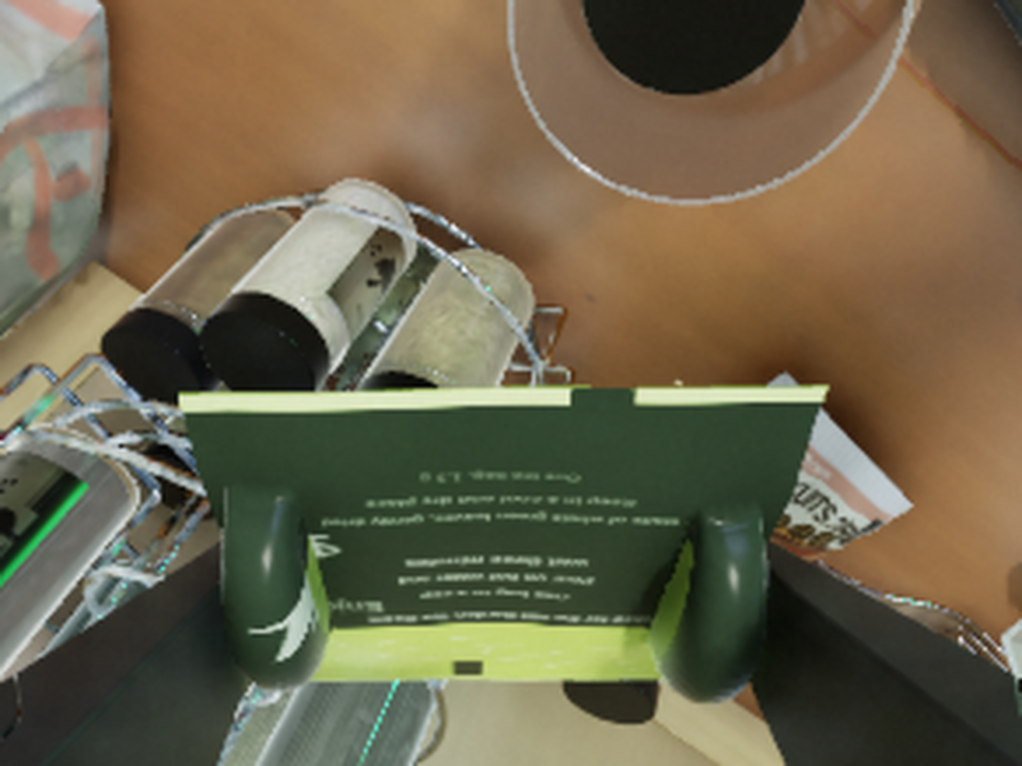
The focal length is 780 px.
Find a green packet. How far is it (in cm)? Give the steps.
Position in the image: (607, 540)
Endpoints: (221, 545), (766, 545)
Apparent size = 766 - 221 = 545 px
Physical size ≈ 6.1 cm
Distance from the camera = focal length · physical size / apparent size = 780 · 6.1 / 545 = 8.7 cm
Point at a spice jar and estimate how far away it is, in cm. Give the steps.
Position in the image: (309, 274)
Endpoints: (280, 237), (376, 310)
Apparent size = √((376 - 280)² + (310 - 237)²) = 121 px
Physical size ≈ 4.2 cm
Distance from the camera = focal length · physical size / apparent size = 780 · 4.2 / 121 = 27.1 cm
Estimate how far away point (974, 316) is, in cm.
26.8
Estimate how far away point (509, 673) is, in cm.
13.3
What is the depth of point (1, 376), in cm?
36.1
